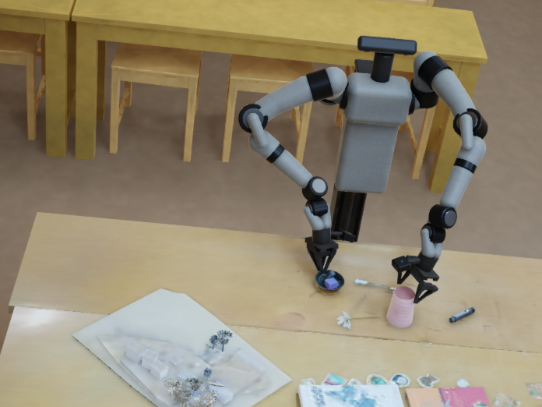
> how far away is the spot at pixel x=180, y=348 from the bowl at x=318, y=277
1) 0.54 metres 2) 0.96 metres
1
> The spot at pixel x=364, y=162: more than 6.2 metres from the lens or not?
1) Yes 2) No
2
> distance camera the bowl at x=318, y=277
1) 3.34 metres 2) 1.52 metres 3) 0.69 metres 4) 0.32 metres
1
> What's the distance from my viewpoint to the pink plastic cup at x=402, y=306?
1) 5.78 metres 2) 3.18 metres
2
